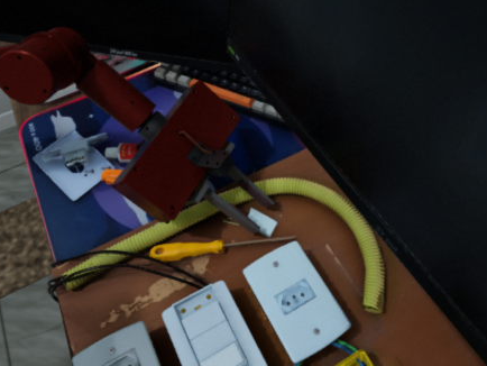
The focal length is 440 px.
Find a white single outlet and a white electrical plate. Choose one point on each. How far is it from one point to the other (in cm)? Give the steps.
White single outlet: pixel (292, 295), depth ≈ 50.4 cm
White electrical plate: pixel (203, 338), depth ≈ 46.2 cm
Difference across the image ≈ 10.1 cm
Depth difference = 50.4 - 46.2 = 4.2 cm
Total distance = sqrt(difference across the image^2 + depth difference^2) = sqrt(10.1^2 + 4.2^2) = 10.9 cm
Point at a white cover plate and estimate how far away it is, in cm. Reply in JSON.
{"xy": [86, 183], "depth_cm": 66.2}
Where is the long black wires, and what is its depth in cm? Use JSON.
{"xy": [138, 267], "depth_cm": 50.4}
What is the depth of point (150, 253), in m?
0.564
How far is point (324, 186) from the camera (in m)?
0.617
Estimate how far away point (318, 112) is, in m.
0.423
